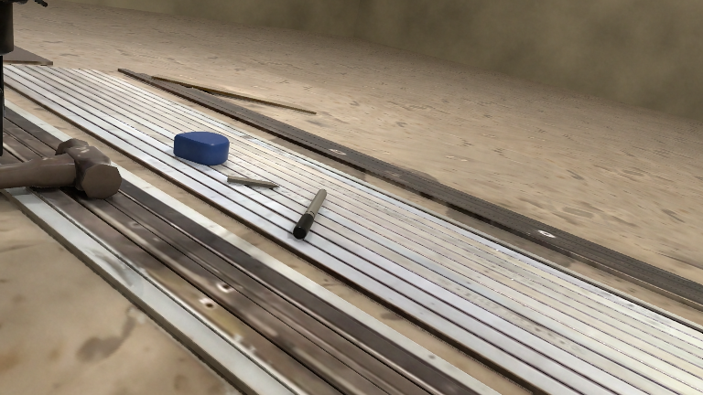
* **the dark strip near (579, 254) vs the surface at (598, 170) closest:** The dark strip near (579, 254)
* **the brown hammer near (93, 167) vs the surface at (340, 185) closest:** The brown hammer near (93, 167)
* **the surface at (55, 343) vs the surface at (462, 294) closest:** The surface at (55, 343)
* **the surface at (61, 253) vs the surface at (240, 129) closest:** The surface at (61, 253)
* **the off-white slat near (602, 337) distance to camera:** 0.47 m
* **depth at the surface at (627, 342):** 0.47 m
